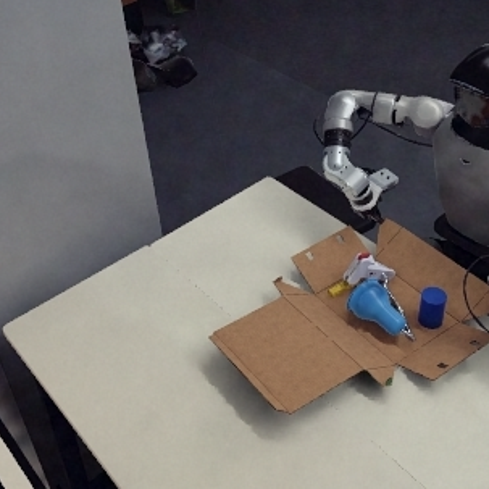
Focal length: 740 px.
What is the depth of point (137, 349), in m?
1.578
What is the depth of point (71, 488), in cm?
198.1
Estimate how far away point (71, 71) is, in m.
1.559
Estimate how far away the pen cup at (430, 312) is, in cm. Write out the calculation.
Real span ≈ 8.9 cm
Edges: (428, 328), (435, 287)
Span in the image = √((435 - 428)² + (328 - 287)²) = 42 px
Distance from the camera = focal length · real span / span in the image = 740 · 8.9 / 42 = 156.8 cm
